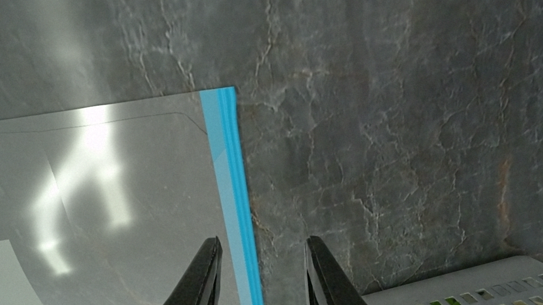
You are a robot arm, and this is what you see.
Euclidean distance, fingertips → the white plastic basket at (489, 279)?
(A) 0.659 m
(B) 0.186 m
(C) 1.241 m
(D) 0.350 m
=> B
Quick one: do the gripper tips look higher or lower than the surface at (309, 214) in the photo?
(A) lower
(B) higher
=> A
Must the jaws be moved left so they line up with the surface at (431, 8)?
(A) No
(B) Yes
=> A
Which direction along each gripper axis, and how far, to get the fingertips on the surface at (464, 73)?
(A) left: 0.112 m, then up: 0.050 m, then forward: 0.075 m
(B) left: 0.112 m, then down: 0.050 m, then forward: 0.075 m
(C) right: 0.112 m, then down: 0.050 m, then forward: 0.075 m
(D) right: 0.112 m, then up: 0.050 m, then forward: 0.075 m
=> D
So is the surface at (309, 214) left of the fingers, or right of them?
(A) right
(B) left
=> A
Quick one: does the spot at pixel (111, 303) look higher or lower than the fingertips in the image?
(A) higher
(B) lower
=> B
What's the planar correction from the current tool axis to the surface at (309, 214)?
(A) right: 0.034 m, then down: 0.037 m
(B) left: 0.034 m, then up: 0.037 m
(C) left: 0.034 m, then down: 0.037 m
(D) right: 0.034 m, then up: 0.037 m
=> A
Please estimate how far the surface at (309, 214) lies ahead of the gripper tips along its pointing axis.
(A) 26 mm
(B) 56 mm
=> B
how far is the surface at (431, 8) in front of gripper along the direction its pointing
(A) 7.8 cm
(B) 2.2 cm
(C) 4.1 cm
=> A
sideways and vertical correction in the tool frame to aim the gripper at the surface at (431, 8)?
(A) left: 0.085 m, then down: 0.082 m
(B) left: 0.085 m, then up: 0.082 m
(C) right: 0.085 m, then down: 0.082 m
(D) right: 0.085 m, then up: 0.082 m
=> D
